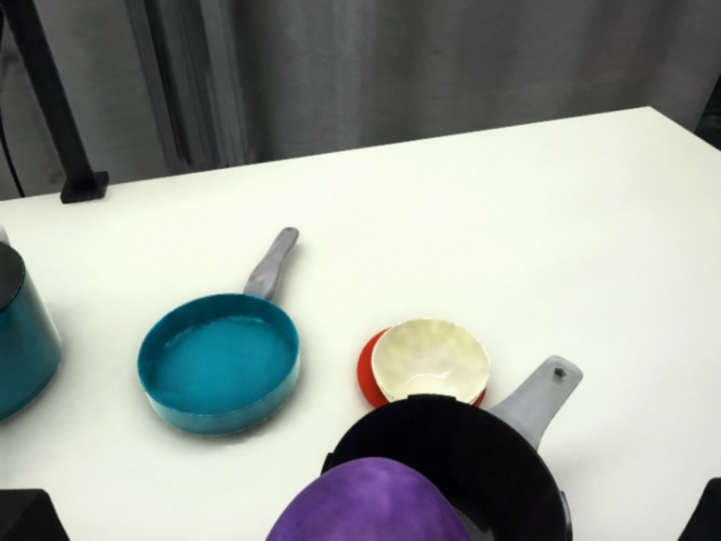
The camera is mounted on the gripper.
the teal frying pan seen at x=222, y=381 distance from lens (inches) = 15.5
depth at the point at x=137, y=339 (inches) = 16.7
the point at x=651, y=428 camera depth (inches) = 14.9
shallower of the point at x=575, y=457 and the point at x=350, y=273 = point at x=575, y=457
camera-nearest of the point at x=534, y=512 and the point at x=266, y=389 = point at x=534, y=512
the point at x=191, y=255 z-depth (inches) = 19.7
direct distance the teal frying pan seen at x=222, y=381–the point at x=651, y=428 (inches) = 12.2
spatial distance the point at x=137, y=339 to the point at x=534, y=512 (inches) = 12.3
